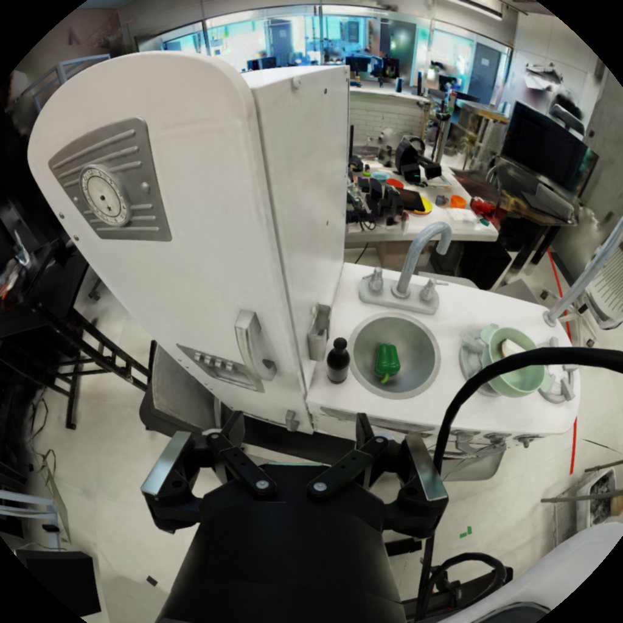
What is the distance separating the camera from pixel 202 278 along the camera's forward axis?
0.194 metres

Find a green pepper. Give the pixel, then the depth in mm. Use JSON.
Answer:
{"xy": [383, 356], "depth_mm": 445}

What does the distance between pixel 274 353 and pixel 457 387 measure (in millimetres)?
311

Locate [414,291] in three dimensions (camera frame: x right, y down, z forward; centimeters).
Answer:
(19.7, -3.9, 47.8)

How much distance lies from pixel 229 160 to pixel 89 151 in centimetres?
10.7

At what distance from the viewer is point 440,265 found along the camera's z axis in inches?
61.43

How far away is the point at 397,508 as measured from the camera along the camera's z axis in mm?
93

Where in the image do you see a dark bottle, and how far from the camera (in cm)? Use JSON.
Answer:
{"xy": [334, 367], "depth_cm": 34.5}

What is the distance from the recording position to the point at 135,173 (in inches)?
4.63

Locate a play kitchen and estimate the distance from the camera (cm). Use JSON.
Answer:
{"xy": [254, 294], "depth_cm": 19.2}

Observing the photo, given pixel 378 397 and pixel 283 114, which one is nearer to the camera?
pixel 283 114

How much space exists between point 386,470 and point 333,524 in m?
0.090

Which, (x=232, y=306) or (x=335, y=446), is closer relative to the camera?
(x=232, y=306)

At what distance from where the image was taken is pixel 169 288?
0.221 metres

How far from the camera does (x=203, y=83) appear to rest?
74 mm

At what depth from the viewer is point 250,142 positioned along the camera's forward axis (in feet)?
0.317

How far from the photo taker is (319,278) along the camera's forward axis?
0.307 metres

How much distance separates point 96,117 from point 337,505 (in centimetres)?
23.6

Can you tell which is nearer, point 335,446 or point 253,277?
point 253,277

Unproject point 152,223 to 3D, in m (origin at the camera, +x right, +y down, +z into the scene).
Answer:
(-0.109, -0.060, 0.152)
